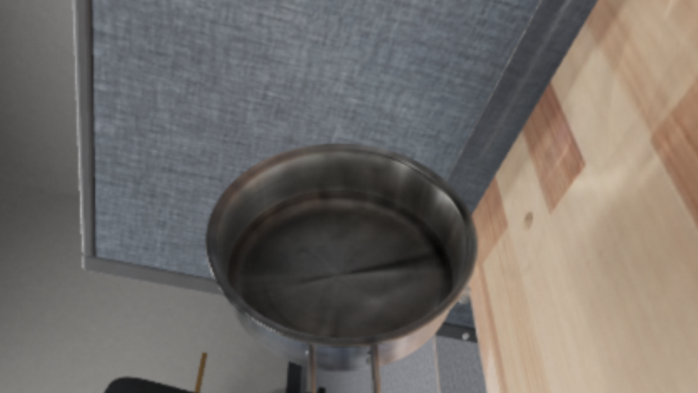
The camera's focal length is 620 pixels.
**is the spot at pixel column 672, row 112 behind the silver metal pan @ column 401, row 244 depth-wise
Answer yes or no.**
No

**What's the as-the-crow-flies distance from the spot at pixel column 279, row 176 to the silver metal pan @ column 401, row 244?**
2.3 inches

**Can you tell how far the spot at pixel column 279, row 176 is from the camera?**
10.1 inches

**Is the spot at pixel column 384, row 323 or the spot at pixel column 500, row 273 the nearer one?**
The spot at pixel column 384, row 323

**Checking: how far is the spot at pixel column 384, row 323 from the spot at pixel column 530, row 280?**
3.5 inches

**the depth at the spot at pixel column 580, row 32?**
11.5 inches

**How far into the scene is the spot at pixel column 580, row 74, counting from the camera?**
11.2 inches

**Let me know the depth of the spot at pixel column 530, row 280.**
11.1 inches

